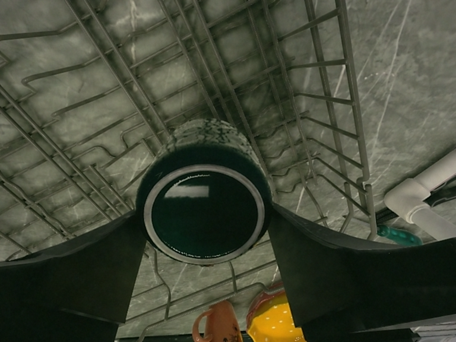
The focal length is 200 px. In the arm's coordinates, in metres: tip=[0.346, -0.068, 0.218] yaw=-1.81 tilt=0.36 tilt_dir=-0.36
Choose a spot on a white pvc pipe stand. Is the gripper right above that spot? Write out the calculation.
White pvc pipe stand: pixel (417, 211)
Spot straight below the gripper: (205, 146)
Error right in the image ≈ 0.274 m
Error up in the image ≈ -0.086 m
Image right, in the arm's axes = (cos(yaw), sin(yaw)) = (cos(-1.81), sin(-1.81)) = (-0.237, -0.972)
Image up, in the arm's axes = (-sin(yaw), cos(yaw)) = (0.972, -0.237)
Move = error right × image right + error up × image up = 0.274 × (-0.237, -0.972) + (-0.086) × (0.972, -0.237) = (-0.149, -0.246) m
New position = tip + move = (0.346, -0.068) + (-0.149, -0.246) = (0.197, -0.314) m
Distance to move = √((-0.149)² + (-0.246)²) = 0.288 m
Lined up (within 0.02 m)? 0.288 ≥ 0.02, so no
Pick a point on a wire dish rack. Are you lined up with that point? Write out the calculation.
Wire dish rack: pixel (340, 7)
Spot straight below the gripper: (205, 146)
Error right in the image ≈ 0.085 m
Error up in the image ≈ 0.115 m
Image right, in the arm's axes = (cos(yaw), sin(yaw)) = (cos(-1.81), sin(-1.81)) = (-0.237, -0.972)
Image up, in the arm's axes = (-sin(yaw), cos(yaw)) = (0.972, -0.237)
Move = error right × image right + error up × image up = 0.085 × (-0.237, -0.972) + 0.115 × (0.972, -0.237) = (0.092, -0.110) m
New position = tip + move = (0.346, -0.068) + (0.092, -0.110) = (0.438, -0.178) m
Distance to move = √(0.092² + (-0.110)²) = 0.143 m
Lined up (within 0.02 m)? 0.143 ≥ 0.02, so no
